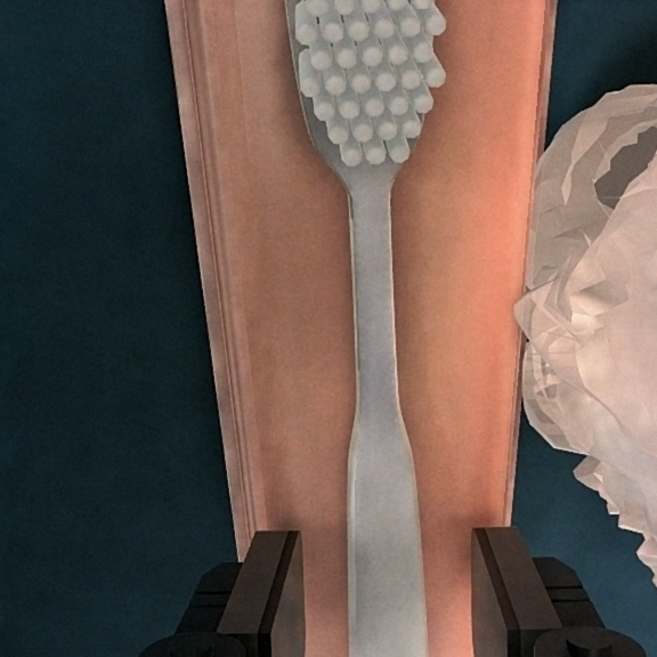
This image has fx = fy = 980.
* **lateral gap from the gripper to point (230,524):** Left: 2.9cm.
* **point (238,424) side relative to gripper (left/right):** Left.
* **point (230,524) forward offset from the jaw tips along the gripper's pointing direction:** 3.6cm.
* **L/R offset from the gripper to point (456,477):** Right: 1.1cm.
* **approach-axis distance from fingertips to point (238,424):** 2.0cm.
